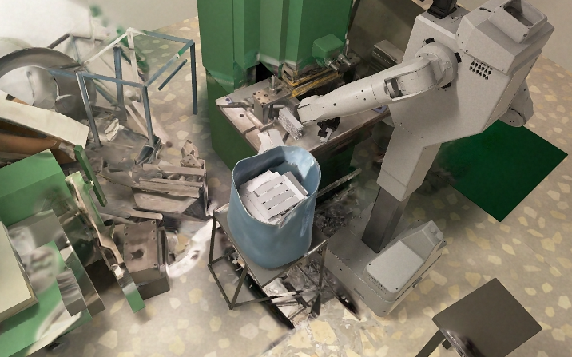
The straight-line distance between the grey-brown metal blocks at (x=184, y=187) and the blue bucket at (x=276, y=239) is 1.03 meters.
Out of the blue bucket at (x=276, y=239) and the grey-brown metal blocks at (x=184, y=187), the one further from the camera is the grey-brown metal blocks.
Relative to the camera, point (x=300, y=155) sits at a depth of 2.11 meters.
Point (x=249, y=33) has a depth from the camera of 2.28 meters.
Along the camera's viewing axis, point (x=301, y=157) is 2.12 meters out.
